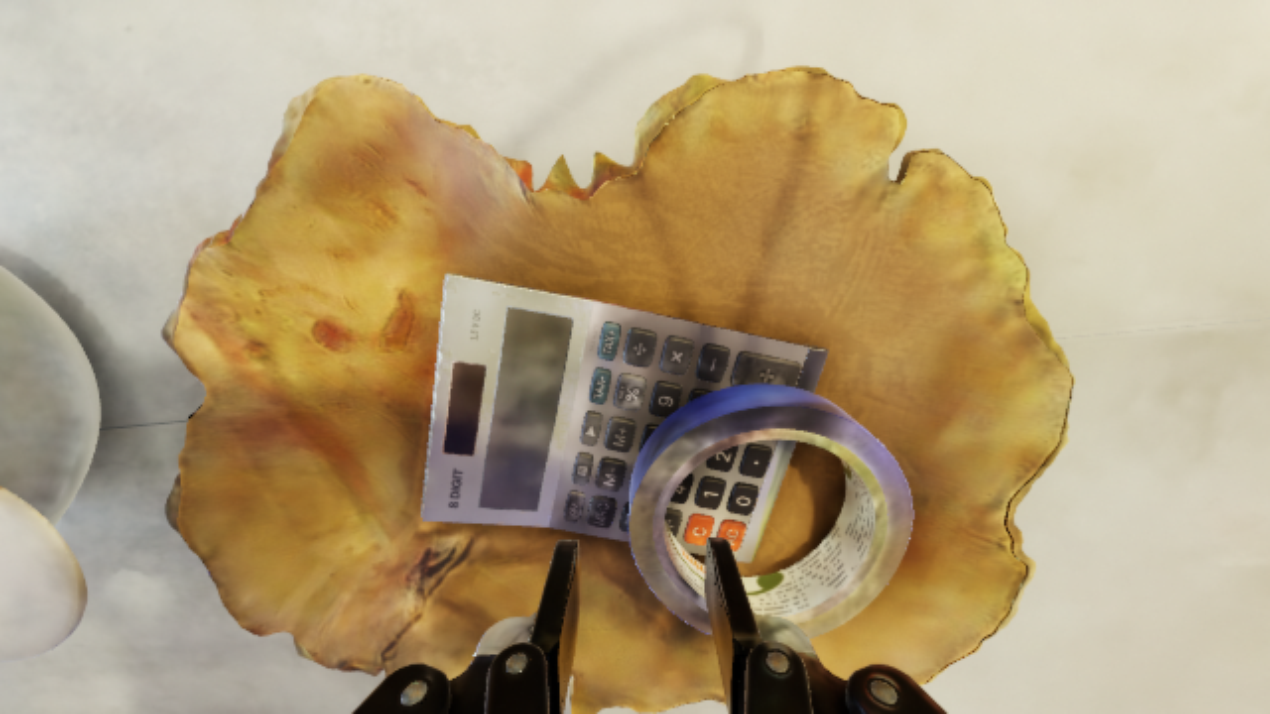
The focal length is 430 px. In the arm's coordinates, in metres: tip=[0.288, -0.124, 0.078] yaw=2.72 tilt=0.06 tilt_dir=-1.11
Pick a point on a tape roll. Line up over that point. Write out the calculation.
Tape roll: at (874, 534)
Where the gripper would land: (643, 534)
Offset right in the picture ~ 0.080 m
Offset up in the picture ~ 0.001 m
Picture right, in the arm's axes = (cos(yaw), sin(yaw)) = (cos(2.72), sin(2.72)) = (-0.912, 0.409)
Picture up, in the arm's axes = (-sin(yaw), cos(yaw)) = (-0.409, -0.912)
Move = offset right * picture right + offset up * picture up = 0.080 * (-0.912, 0.409) + 0.001 * (-0.409, -0.912) = (-0.073, 0.032) m
Goal = tip + move = (0.288, -0.124) + (-0.073, 0.032) = (0.215, -0.092) m
Length of the move = sqrt((-0.073)**2 + 0.032**2) = 0.080 m
Already lined up (within 0.02 m)? 0.080 >= 0.02, so no
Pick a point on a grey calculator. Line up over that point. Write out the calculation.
Grey calculator: at (582, 365)
Where the gripper would land: (643, 534)
Offset right in the picture ~ -0.024 m
Offset up in the picture ~ 0.056 m
Picture right, in the arm's axes = (cos(yaw), sin(yaw)) = (cos(2.72), sin(2.72)) = (-0.912, 0.409)
Picture up, in the arm's axes = (-sin(yaw), cos(yaw)) = (-0.409, -0.912)
Move = offset right * picture right + offset up * picture up = -0.024 * (-0.912, 0.409) + 0.056 * (-0.409, -0.912) = (-0.001, -0.061) m
Goal = tip + move = (0.288, -0.124) + (-0.001, -0.061) = (0.287, -0.185) m
Length of the move = sqrt((-0.001)**2 + (-0.061)**2) = 0.061 m
Already lined up (within 0.02 m)? 0.061 >= 0.02, so no
